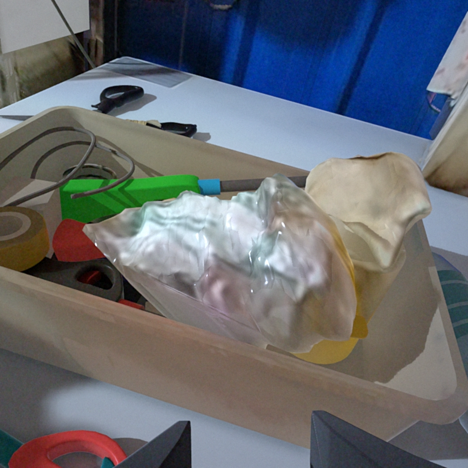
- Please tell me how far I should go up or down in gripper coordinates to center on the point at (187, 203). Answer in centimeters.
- Up by 4.6 centimeters
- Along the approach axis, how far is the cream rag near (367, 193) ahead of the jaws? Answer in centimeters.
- 16.7 centimeters
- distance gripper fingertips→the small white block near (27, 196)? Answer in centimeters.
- 22.1 centimeters
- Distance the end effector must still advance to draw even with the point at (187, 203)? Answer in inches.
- 4.7 inches
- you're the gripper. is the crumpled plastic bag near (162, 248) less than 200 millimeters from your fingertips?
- Yes
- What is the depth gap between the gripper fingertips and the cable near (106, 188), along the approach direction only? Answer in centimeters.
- 20.5 centimeters
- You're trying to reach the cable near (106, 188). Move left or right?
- Left
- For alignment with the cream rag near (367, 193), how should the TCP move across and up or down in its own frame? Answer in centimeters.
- Right by 7.9 centimeters; up by 4.9 centimeters
